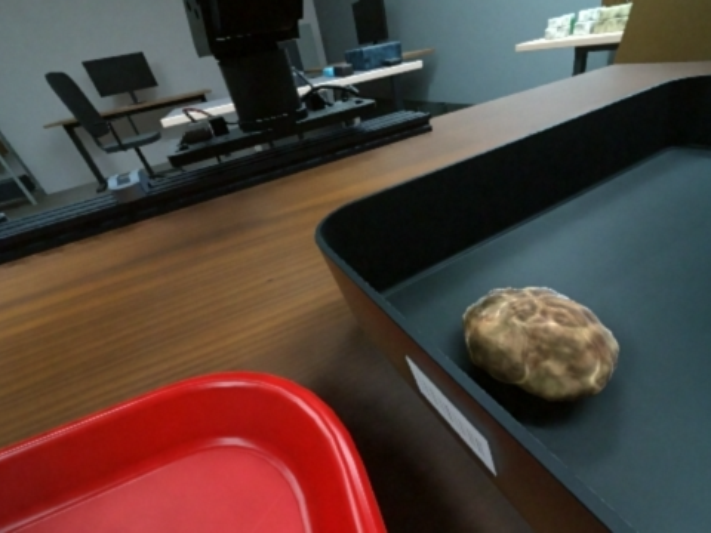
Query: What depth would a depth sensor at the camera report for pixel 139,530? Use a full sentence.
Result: From where the picture was taken, pixel 139,530 is about 9.0 cm away.
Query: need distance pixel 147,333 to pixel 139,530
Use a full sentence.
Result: A straight line from pixel 147,333 to pixel 139,530 would be 9.8 cm long.
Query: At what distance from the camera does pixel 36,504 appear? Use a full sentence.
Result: The camera is separated from pixel 36,504 by 10.1 cm.
